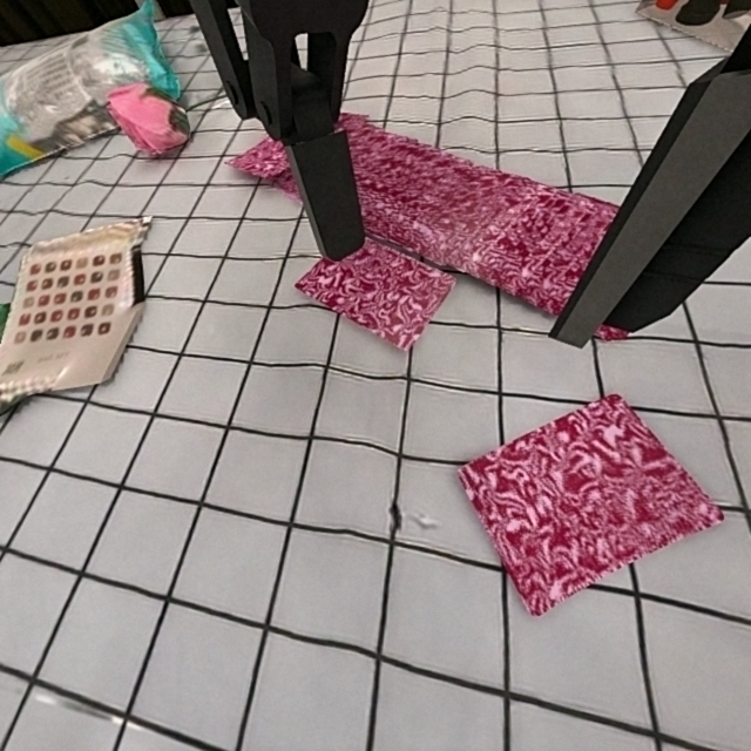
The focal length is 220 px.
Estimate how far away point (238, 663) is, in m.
0.091
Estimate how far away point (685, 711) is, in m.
0.076
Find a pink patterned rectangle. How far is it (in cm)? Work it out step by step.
Pixel: (555, 499)
Endpoints: (494, 544), (669, 453)
Apparent size = sqrt((669 - 494)^2 + (544 - 453)^2) = 197 px
Physical size: about 8.7 cm
Distance from the camera = focal length * physical size / apparent size = 220 * 8.7 / 197 = 9.7 cm
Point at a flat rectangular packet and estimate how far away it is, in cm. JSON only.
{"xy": [51, 311], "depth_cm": 15.6}
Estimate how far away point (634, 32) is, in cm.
20.6
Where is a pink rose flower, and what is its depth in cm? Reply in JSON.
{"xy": [156, 116], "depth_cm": 19.0}
